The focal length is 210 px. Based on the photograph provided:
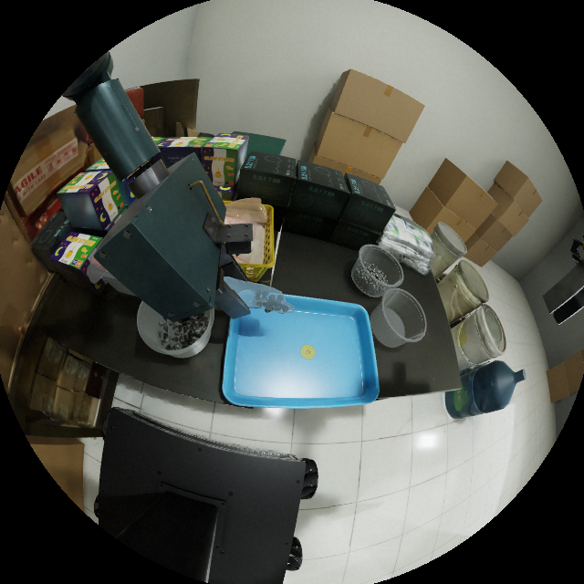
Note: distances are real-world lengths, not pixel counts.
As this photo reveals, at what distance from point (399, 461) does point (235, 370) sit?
95.4cm

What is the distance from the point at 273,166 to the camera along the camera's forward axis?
1.281ft

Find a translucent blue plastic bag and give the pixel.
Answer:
[251, 297]

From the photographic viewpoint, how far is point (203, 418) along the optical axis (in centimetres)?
62.7

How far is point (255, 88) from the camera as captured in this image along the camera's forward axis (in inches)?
45.11

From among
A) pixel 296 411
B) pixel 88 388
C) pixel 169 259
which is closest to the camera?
pixel 169 259

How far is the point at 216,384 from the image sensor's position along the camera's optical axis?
0.283 meters

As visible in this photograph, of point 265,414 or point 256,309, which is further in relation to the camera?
point 265,414

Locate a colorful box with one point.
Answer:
(76, 252)

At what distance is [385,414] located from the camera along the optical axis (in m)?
0.781

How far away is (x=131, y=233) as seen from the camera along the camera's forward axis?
83 mm

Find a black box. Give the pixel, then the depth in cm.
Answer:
(318, 198), 41.3 cm

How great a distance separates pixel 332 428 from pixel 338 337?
583 millimetres

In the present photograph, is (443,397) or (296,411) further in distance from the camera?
(443,397)

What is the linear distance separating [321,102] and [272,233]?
5.695ft

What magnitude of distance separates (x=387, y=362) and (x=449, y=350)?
0.761 ft

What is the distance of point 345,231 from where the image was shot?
483 mm

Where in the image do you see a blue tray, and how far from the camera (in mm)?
(285, 363), 325 mm

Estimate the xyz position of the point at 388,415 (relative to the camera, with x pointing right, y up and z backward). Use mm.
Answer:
(446, -573, -780)

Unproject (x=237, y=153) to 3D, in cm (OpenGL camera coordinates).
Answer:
(-10.9, 27.7, -34.6)

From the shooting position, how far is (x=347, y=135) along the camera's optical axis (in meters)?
1.136
